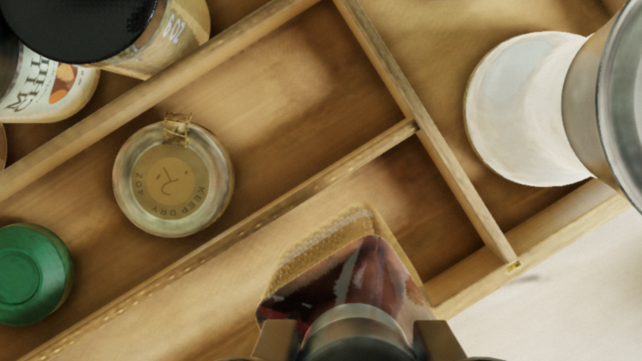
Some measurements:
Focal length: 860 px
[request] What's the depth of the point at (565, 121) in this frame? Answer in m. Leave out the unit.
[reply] 0.221
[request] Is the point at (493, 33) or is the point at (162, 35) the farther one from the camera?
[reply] point at (493, 33)
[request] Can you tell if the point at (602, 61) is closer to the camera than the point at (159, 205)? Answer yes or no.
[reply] yes
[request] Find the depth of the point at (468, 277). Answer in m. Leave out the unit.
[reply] 0.328
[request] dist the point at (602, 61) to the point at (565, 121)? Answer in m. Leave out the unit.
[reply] 0.055
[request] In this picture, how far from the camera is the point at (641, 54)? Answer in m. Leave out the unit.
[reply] 0.166
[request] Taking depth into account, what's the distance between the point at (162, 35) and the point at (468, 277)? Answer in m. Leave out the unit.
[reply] 0.145
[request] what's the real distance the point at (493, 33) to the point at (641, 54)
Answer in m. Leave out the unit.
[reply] 0.191
